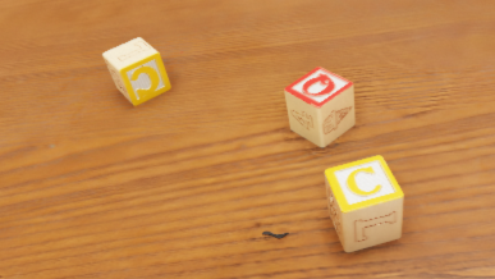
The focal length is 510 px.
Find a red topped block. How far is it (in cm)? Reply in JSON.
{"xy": [310, 96], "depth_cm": 28.4}
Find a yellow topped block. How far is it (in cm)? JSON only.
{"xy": [353, 187], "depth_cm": 23.1}
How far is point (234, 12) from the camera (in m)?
0.428
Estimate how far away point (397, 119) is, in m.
0.308
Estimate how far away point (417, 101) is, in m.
0.317
